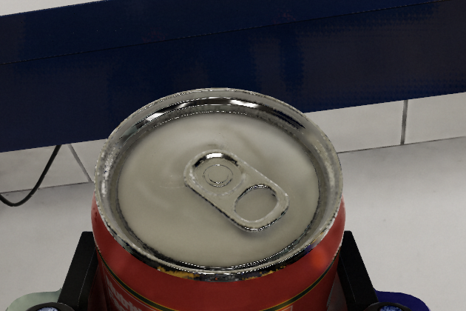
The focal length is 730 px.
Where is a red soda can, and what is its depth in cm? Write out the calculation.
Pixel: (189, 198)
Endpoints: (90, 216), (345, 216)
Size in the image = 345 − 90 = 255 px
Physical size ≈ 5.4 cm
Depth = focal length × physical size / size in the image = 730 × 5.4 / 255 = 15.5 cm
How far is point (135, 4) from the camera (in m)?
0.222
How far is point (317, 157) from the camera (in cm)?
16.7
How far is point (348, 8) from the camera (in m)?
0.227
